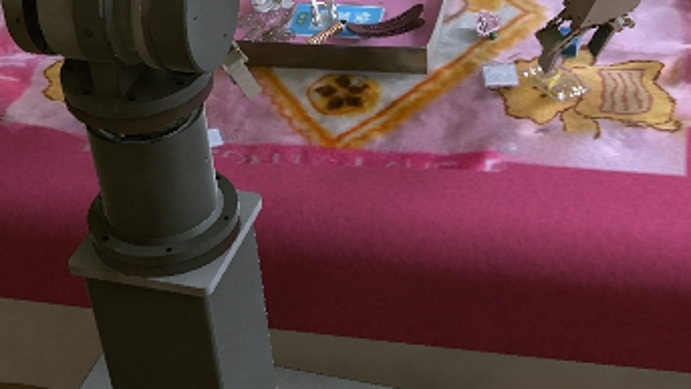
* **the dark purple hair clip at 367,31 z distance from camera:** 1.78 meters.
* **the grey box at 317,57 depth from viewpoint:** 1.74 meters.
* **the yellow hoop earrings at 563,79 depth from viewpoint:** 1.67 meters.
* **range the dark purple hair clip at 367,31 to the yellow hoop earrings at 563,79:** 0.28 meters.
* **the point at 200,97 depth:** 1.06 meters.
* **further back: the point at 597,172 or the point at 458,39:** The point at 458,39.
